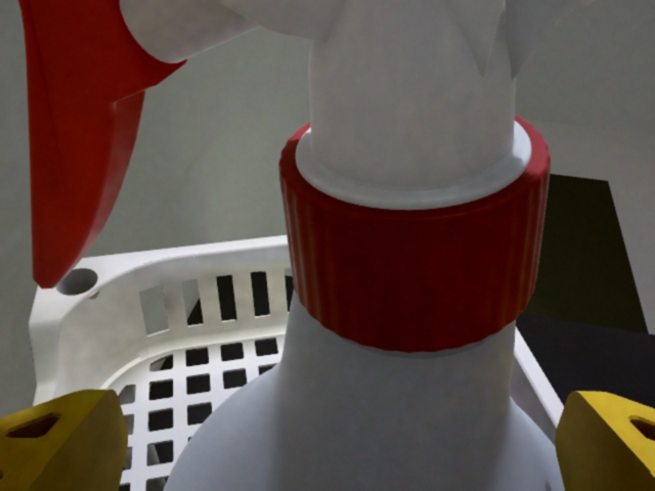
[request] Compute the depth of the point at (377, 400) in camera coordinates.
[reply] 71 millimetres from the camera.
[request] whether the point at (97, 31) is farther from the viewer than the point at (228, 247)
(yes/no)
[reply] No
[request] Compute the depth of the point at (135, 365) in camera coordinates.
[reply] That's 242 millimetres.
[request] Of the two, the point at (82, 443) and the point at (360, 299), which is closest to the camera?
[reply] That would be the point at (360, 299).
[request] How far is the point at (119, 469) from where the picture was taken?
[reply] It's roughly 96 millimetres from the lens.
